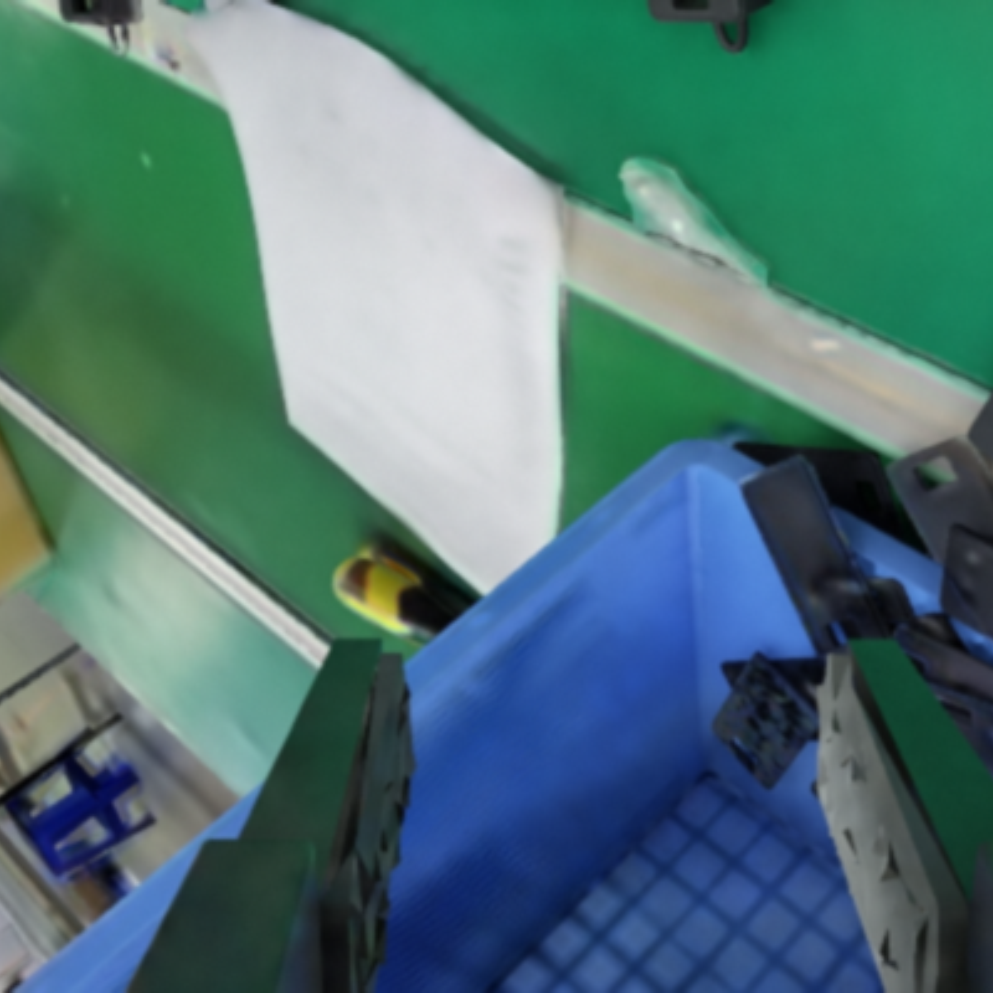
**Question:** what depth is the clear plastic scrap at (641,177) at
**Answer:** 473 millimetres

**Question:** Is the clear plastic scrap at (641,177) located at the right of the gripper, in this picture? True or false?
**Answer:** true

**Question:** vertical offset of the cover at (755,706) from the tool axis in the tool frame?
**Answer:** down by 193 millimetres

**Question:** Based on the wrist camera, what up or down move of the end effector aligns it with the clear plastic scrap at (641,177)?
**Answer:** up by 3 millimetres

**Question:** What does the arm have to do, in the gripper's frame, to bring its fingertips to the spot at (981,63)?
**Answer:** right by 106 millimetres, then up by 45 millimetres, then forward by 260 millimetres

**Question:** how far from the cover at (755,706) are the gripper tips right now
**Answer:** 416 millimetres

